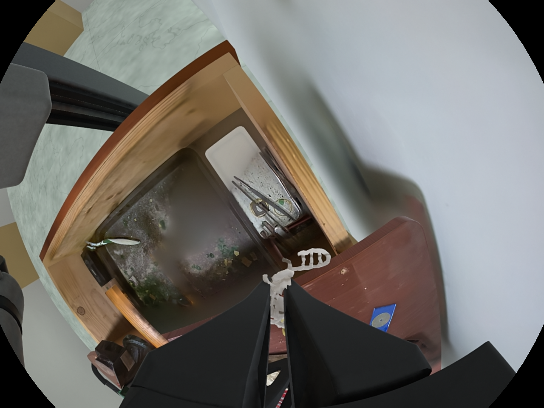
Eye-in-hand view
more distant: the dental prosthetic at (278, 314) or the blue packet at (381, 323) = the blue packet
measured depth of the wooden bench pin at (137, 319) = 20.2 centimetres
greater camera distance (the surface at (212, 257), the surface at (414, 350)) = the surface at (212, 257)
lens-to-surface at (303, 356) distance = 6.5 centimetres
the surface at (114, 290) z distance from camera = 19.5 centimetres
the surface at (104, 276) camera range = 36.5 centimetres
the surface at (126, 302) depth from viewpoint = 20.0 centimetres
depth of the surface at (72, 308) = 27.4 centimetres
